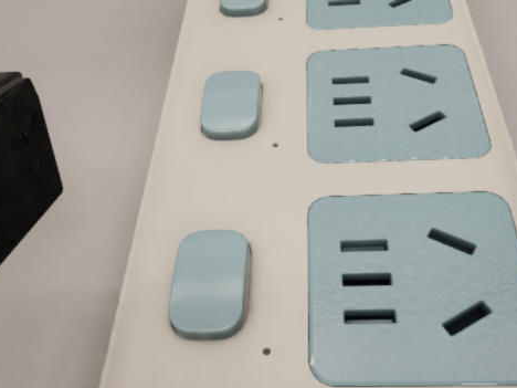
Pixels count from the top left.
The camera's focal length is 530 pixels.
Q: Is the gripper currently to the right of the surface at column 117, row 34, so that it must move left?
A: yes
Q: If I wanted my jaws lined up with the surface at column 80, row 79, how far would I slide sideways? I need it in centimetres. Roughly is fine.
A: 7 cm left
Q: From the end effector's own viewpoint, up or down to point at the surface at column 202, row 2?
A: up
Q: Compute the lateral displacement of the surface at column 202, row 2 from the center of the fingertips. I need it in centimetres. Roughly is fine.
A: 3 cm left
Q: remaining TCP advance to the surface at column 80, row 79? I need it in centimetres. Roughly is fine.
A: 7 cm
